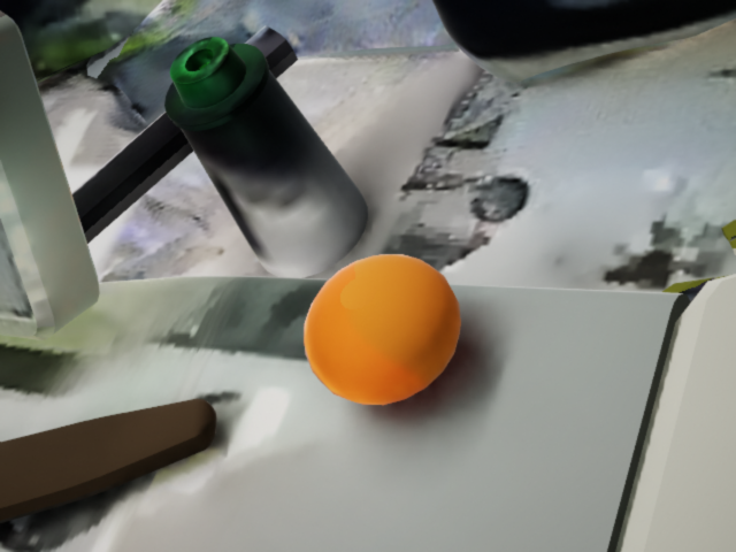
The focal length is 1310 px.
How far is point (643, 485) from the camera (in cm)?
24.1
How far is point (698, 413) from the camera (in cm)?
24.0
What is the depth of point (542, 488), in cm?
24.8
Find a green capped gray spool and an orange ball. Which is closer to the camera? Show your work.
Green capped gray spool: at (217, 104), depth ≈ 59.6 cm
Orange ball: at (383, 326), depth ≈ 25.8 cm
Depths: 25.8 < 59.6
Answer: orange ball
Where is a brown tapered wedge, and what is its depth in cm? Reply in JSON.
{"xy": [62, 477], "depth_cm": 28.8}
